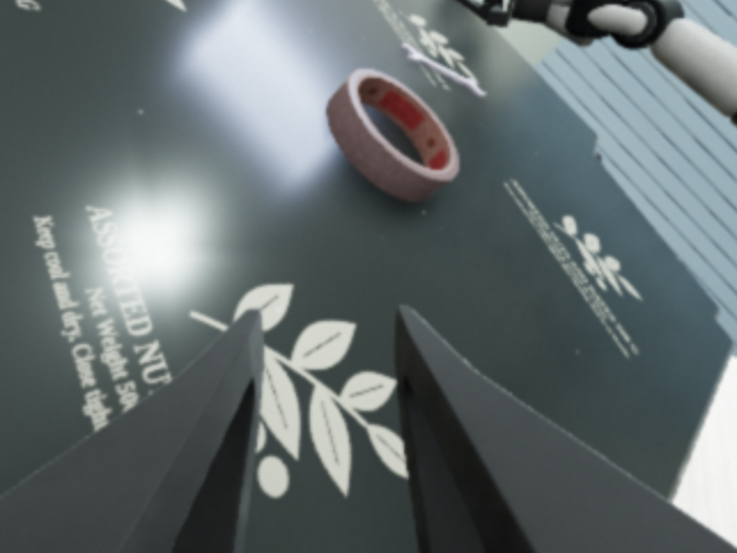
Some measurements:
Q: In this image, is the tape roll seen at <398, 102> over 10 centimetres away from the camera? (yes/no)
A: Yes
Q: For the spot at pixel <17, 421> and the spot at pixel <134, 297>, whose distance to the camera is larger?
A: The spot at pixel <134, 297>
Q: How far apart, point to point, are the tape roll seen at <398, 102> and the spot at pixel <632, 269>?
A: 31.3 centimetres
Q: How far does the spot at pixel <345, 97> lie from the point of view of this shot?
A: 29.9 centimetres
